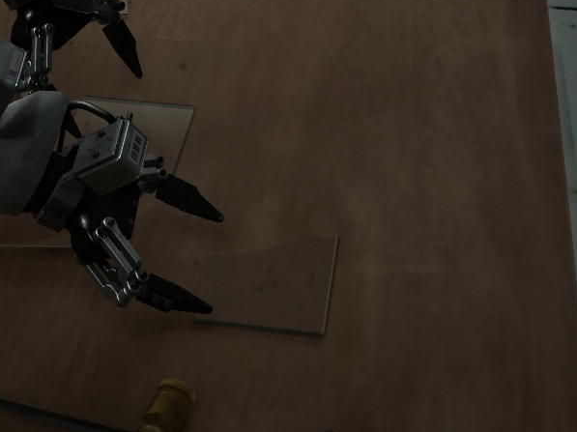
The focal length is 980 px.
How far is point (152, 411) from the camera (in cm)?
68.2
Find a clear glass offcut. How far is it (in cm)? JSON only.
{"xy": [236, 280], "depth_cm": 80.3}
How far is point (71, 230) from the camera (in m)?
0.72
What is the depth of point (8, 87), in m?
0.65
